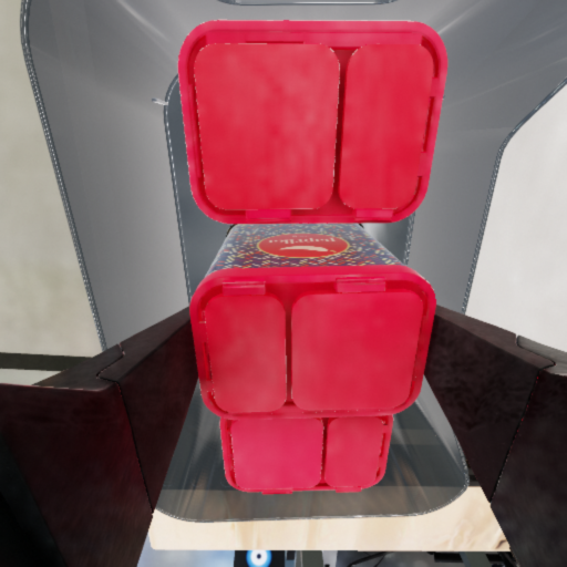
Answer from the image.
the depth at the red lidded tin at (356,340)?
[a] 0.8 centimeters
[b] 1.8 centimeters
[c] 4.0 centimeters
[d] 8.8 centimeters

d

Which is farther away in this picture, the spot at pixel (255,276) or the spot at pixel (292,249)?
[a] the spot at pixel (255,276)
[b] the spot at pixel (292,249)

b

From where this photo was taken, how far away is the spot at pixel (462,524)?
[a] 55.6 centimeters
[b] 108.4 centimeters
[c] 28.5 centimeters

c

